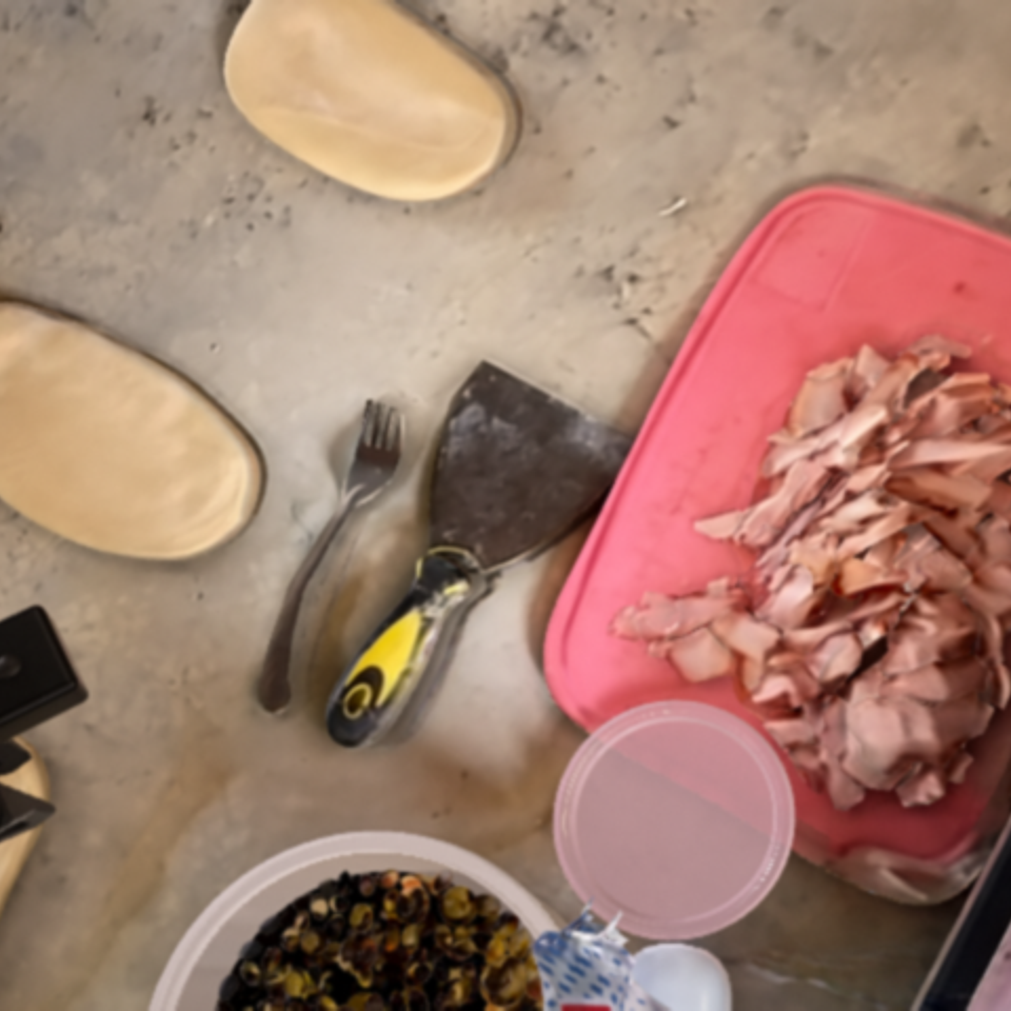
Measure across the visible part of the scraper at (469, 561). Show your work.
Actual size ~ 20.7 cm
Endpoints: (376, 741), (555, 396)
Size in pixels = sqrt((555 - 376)**2 + (741 - 396)**2) = 389 px
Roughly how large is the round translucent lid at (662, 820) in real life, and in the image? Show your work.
Actual size ~ 11.9 cm
Endpoints: (554, 820), (794, 820)
Size in pixels = 794 - 554 = 240 px
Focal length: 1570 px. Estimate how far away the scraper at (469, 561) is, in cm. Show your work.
Distance = focal length * actual size / size in pixels = 1570 * 20.7 / 389 = 83.5 cm
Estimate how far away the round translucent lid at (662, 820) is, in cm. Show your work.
Distance = focal length * actual size / size in pixels = 1570 * 11.9 / 240 = 77.8 cm
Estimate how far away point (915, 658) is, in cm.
76.5
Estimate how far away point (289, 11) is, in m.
0.950
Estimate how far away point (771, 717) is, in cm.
77.8
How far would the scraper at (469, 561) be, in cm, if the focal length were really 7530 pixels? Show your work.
Distance = focal length * actual size / size in pixels = 7530 * 20.7 / 389 = 400.7 cm
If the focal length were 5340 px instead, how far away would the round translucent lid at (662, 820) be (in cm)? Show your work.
Distance = focal length * actual size / size in pixels = 5340 * 11.9 / 240 = 264.8 cm
